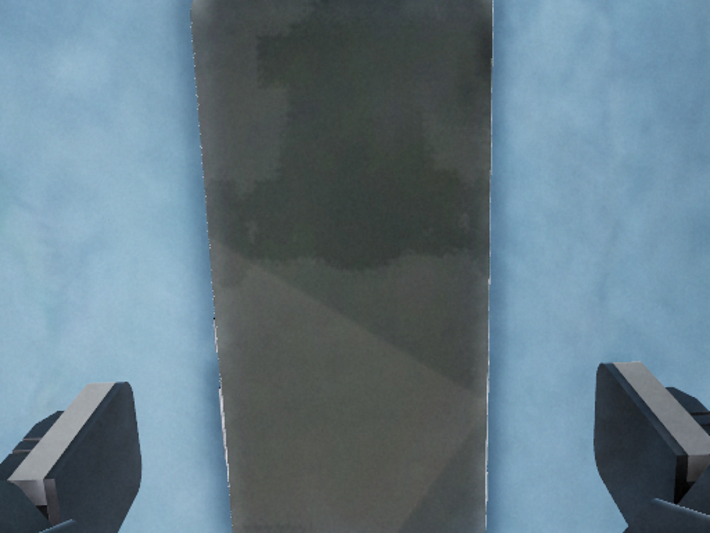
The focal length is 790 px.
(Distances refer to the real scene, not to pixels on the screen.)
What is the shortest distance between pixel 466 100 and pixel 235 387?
0.318 ft

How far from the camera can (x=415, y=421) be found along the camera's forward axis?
21.6 cm

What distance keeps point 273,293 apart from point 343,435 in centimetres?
4.4

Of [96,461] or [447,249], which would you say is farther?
[447,249]

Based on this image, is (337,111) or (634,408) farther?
(337,111)

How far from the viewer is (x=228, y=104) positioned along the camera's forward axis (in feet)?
0.637

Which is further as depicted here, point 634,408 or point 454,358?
point 454,358

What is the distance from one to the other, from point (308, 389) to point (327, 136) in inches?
2.68

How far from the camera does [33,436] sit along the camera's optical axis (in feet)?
0.428

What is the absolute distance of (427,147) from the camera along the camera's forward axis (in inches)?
7.75

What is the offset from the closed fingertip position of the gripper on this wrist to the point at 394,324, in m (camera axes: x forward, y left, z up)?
(0.057, -0.009, 0.012)

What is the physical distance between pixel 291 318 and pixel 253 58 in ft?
0.219

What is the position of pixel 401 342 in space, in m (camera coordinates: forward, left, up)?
(0.210, -0.012, -0.020)

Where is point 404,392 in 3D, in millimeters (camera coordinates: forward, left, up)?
(214, -13, -34)

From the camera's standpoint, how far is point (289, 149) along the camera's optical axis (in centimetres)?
19.7

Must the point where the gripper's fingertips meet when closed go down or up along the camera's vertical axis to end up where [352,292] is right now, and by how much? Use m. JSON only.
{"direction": "up", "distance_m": 0.020}

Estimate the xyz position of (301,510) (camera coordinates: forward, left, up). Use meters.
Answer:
(0.223, 0.015, -0.069)

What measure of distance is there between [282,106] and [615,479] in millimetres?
115

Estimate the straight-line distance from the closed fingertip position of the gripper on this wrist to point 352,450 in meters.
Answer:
0.070

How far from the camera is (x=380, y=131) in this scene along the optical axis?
0.643ft

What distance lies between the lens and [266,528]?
0.225 m

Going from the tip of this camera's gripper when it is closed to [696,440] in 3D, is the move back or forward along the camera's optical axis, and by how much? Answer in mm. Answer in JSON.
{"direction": "back", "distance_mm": 41}

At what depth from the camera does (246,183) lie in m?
0.199

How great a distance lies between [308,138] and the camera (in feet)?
0.644

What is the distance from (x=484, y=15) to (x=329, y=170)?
5.3 cm
